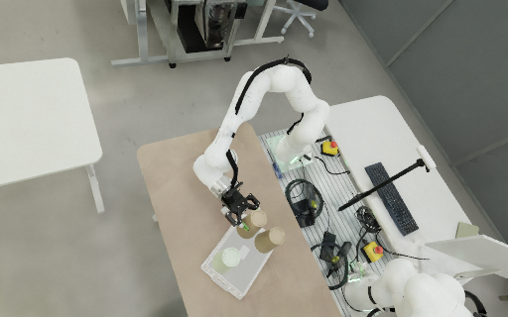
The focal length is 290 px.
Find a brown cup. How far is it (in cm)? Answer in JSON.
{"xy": [252, 222], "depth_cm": 106.5}
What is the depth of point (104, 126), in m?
2.26
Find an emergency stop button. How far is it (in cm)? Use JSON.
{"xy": [369, 249], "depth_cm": 153.8}
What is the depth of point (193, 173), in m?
1.35
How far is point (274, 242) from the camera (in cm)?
107.3
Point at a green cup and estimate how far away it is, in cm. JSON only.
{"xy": [218, 263], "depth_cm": 104.3}
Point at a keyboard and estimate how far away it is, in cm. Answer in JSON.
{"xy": [387, 198], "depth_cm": 168.2}
